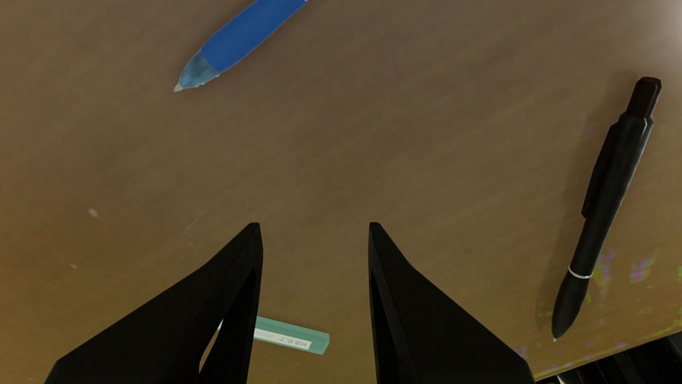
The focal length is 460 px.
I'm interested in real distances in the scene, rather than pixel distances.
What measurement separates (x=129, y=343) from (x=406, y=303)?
5.3 centimetres

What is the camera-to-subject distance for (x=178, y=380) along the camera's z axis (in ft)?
0.27

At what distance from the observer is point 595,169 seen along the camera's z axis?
179mm

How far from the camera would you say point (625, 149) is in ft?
0.55

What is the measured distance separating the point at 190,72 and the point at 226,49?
16 mm

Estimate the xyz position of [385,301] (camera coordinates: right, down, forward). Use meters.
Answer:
(0.010, 0.026, 0.108)

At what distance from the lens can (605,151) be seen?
0.17 meters

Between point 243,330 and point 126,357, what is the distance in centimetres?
5.5

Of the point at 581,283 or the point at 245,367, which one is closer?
the point at 245,367

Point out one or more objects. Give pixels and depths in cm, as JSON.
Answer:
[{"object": "black mechanical pencil", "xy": [630, 141], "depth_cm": 16.6}, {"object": "blue ballpoint pen", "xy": [204, 63], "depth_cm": 15.0}, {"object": "clear green lead case", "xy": [301, 340], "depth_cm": 23.3}]

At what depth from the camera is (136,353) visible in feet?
0.26

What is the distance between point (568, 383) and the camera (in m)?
0.57

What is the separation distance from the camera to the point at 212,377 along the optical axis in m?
0.12

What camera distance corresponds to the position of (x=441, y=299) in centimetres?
9.6

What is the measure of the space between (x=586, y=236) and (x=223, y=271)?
0.515 feet

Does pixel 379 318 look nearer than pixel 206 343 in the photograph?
No

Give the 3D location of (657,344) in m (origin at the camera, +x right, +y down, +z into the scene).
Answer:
(0.327, 0.157, 0.472)

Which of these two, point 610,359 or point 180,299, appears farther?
point 610,359
